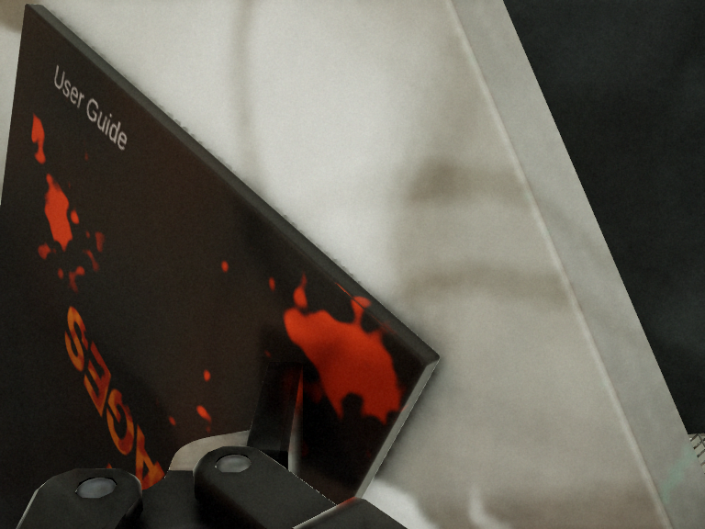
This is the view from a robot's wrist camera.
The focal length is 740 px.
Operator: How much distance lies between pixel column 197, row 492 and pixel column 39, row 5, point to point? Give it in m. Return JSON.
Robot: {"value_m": 0.152}
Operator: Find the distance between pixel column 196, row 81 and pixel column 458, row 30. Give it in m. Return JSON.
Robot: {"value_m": 0.069}
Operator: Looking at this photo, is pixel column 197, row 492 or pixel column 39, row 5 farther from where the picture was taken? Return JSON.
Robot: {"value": "pixel column 39, row 5"}
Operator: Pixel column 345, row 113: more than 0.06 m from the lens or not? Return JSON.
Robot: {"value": true}
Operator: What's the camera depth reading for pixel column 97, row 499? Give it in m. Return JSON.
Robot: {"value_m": 0.099}
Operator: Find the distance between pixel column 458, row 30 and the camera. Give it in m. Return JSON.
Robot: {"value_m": 0.119}
